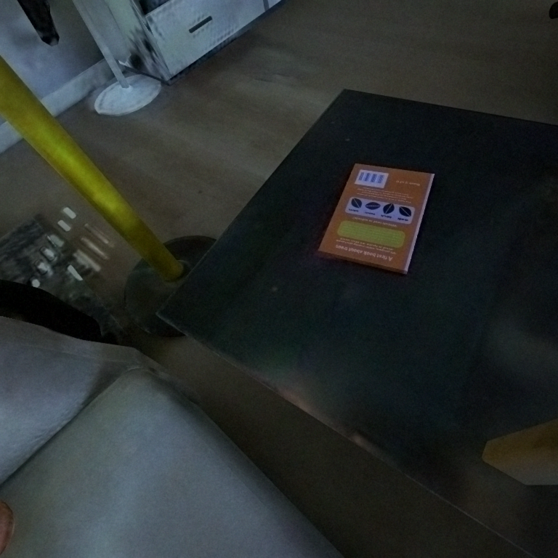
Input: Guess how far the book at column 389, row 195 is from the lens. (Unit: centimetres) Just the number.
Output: 54.0
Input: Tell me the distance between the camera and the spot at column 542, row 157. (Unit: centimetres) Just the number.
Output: 53.8
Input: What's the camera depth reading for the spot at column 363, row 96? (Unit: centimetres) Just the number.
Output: 70.1
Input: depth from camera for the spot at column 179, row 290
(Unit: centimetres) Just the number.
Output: 52.9
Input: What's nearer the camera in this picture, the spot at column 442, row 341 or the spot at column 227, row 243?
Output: spot at column 442, row 341
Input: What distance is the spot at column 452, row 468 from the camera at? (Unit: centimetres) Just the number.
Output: 34.9
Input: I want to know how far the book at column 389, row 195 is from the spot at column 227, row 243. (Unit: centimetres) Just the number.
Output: 27.2
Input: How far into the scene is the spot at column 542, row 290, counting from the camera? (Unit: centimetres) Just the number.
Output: 42.8
